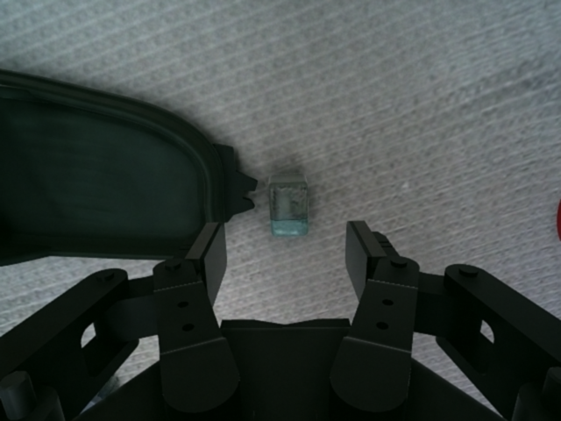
For pixel (429, 18) versus pixel (142, 326), the deeper object is pixel (429, 18).
Of the small rounded block seen at (280, 230) and pixel (498, 271), the one sitting further away is pixel (498, 271).
From where the picture was taken, pixel (113, 42) is about 20 cm away.
Measured from the camera, pixel (275, 75) is 21 cm away.
The z-distance from the camera to pixel (318, 129) is 22 cm.
